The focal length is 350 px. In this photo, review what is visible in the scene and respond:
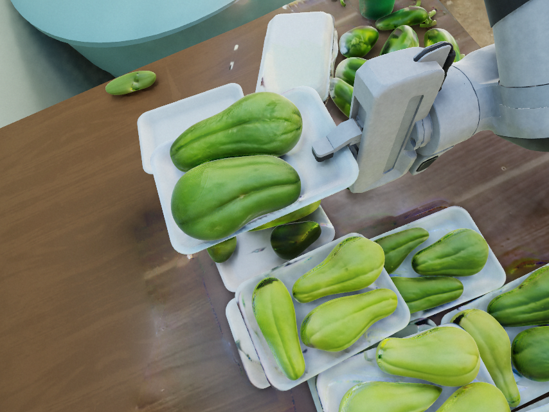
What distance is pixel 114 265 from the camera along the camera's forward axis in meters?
0.653

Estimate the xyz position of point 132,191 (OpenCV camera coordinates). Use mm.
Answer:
(-278, -28, 702)

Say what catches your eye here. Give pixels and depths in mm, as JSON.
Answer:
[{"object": "thick green chayote", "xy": [218, 201], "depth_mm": 324}]

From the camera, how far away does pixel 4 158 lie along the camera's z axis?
79.2 cm

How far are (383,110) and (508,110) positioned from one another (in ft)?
0.404

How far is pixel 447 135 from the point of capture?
35.4 centimetres

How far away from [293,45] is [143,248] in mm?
454

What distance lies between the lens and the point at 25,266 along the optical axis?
68.5 cm

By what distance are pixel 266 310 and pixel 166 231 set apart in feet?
0.963

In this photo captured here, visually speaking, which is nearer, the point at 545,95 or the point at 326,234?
the point at 545,95

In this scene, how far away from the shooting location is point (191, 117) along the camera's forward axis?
0.653 m

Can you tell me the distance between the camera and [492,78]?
347 millimetres

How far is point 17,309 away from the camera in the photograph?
0.656m

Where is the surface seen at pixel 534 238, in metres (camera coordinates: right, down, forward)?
(0.404, 0.050, 0.539)

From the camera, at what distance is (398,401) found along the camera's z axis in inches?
16.06

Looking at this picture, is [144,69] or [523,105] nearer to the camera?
[523,105]

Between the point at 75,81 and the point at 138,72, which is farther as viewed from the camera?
the point at 75,81

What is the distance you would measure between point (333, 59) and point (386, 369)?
56.3cm
